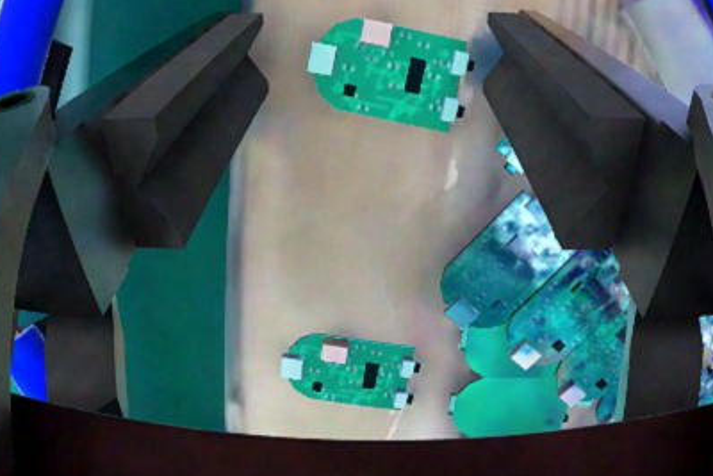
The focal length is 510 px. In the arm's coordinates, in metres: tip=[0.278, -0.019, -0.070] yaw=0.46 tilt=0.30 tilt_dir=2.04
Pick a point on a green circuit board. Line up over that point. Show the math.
Green circuit board: at (350, 66)
Where the gripper would land: (375, 48)
Error right in the image ≈ -0.007 m
Error up in the image ≈ -0.005 m
Image right, in the arm's axes = (cos(yaw), sin(yaw)) = (cos(0.46), sin(0.46)) = (0.896, 0.444)
Image up, in the arm's axes = (-sin(yaw), cos(yaw)) = (-0.444, 0.896)
Move = error right × image right + error up × image up = -0.007 × (0.896, 0.444) + (-0.005) × (-0.444, 0.896) = (-0.004, -0.008) m
Goal = tip + move = (0.278, -0.019) + (-0.004, -0.008) = (0.274, -0.027) m
Length of the move = √((-0.004)² + (-0.008)²) = 0.009 m
Lined up already (within 0.02 m)? 0.009 < 0.02, so yes
